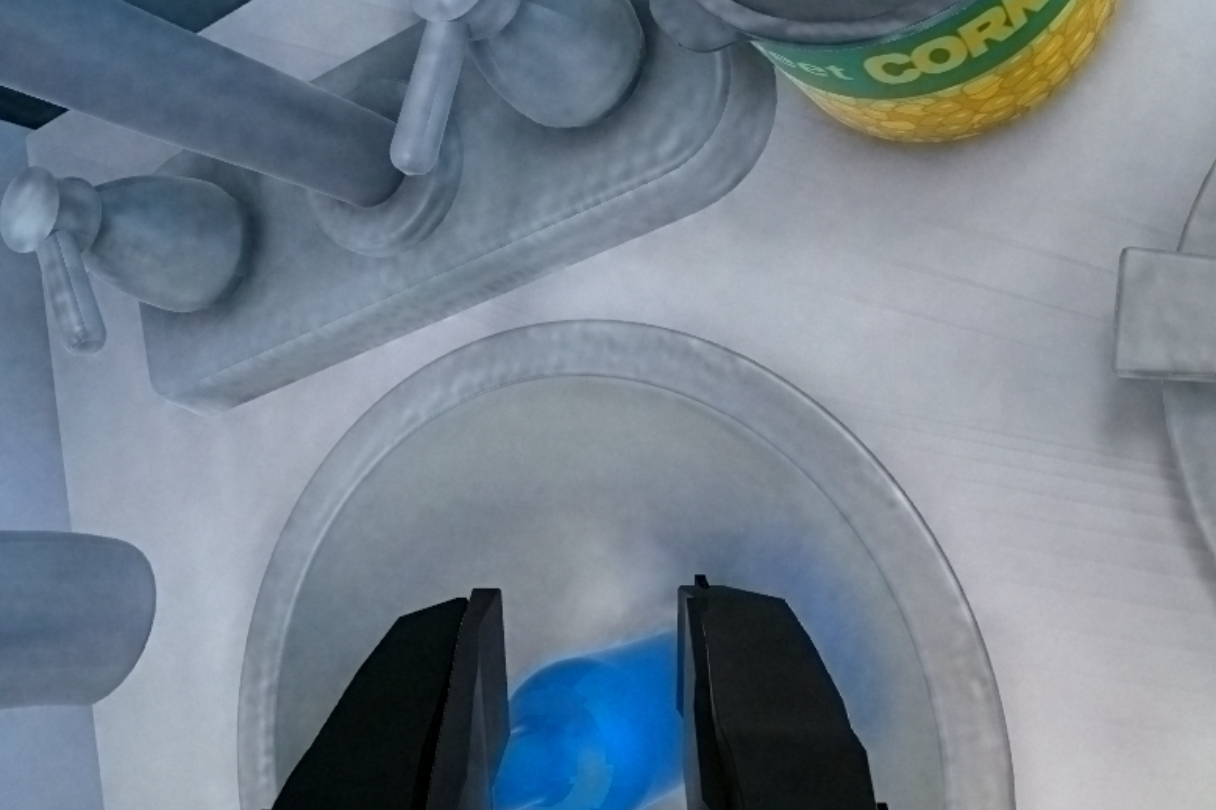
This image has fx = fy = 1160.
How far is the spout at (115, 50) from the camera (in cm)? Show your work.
Actual size ≈ 1.8 cm
Edges: (93, 118), (131, 4)
Size in pixels = sqrt((131 - 93)^2 + (118 - 4)^2) = 120 px
Depth = focal length * actual size / size in pixels = 1160 * 1.8 / 120 = 17.4 cm
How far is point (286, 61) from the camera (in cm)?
27.9
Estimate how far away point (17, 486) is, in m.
0.279
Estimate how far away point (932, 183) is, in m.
0.205
